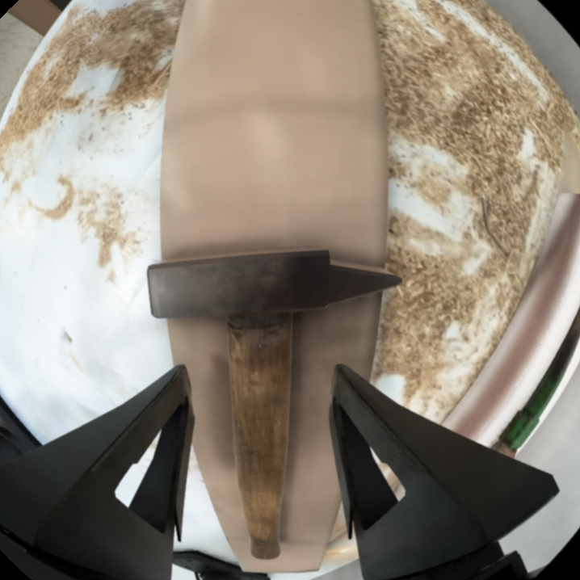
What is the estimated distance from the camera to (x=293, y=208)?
0.11 meters

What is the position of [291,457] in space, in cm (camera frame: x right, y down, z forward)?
(0.1, 10.9, 15.1)

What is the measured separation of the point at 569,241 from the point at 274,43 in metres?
0.24

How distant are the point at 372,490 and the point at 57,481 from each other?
0.08 m

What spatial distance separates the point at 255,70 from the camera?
0.291 feet

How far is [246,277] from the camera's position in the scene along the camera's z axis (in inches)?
3.78

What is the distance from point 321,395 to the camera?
13.7cm

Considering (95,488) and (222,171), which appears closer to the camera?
(95,488)

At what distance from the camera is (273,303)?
100 millimetres

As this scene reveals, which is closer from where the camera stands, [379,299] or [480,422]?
[379,299]

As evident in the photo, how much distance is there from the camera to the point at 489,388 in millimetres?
160

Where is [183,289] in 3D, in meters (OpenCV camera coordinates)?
(-0.040, 0.000, 0.095)

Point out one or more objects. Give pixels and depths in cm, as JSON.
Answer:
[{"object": "hammer", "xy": [258, 354], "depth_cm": 10.7}, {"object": "chisel", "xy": [554, 375], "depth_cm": 13.1}]

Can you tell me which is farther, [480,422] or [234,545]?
[234,545]

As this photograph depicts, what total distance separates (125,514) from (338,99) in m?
0.16

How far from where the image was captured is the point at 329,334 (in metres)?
0.13

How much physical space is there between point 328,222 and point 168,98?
3.63 inches

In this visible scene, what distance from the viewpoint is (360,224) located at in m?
0.11
